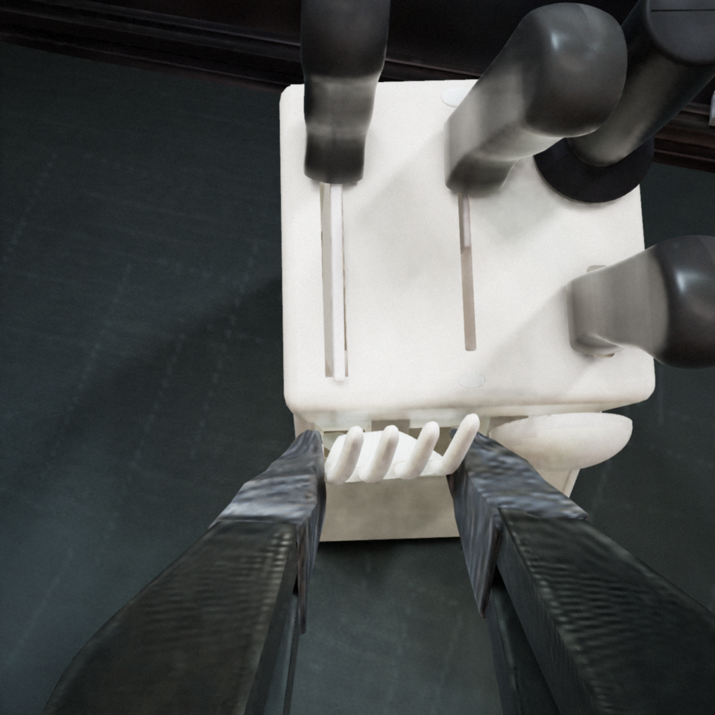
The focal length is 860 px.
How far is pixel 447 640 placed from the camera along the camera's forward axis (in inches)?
9.35

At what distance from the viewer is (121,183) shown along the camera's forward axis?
0.359 m

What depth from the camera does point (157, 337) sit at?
1.005 ft

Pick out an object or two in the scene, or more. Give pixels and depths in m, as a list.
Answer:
- toy fork (350, 458): 0.130 m
- toy spoon (572, 447): 0.162 m
- toy kitchen knife (542, 102): 0.116 m

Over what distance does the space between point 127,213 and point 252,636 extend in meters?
0.278

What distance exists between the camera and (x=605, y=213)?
16.6cm

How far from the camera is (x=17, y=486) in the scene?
0.269m

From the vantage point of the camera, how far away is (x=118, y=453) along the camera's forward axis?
27.6cm

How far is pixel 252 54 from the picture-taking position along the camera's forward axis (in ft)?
1.264

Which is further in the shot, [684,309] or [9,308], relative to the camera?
[9,308]

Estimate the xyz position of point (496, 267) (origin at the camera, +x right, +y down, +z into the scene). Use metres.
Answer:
(0.027, -0.017, 0.165)

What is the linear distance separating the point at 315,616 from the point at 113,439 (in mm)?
90

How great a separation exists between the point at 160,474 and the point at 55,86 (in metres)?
0.224

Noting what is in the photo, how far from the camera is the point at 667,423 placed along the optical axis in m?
0.282

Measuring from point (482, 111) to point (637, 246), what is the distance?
0.151 feet

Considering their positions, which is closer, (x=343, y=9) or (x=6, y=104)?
(x=343, y=9)

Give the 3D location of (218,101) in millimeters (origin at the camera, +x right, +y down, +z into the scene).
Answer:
(-64, -117, 394)

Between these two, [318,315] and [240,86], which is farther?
[240,86]
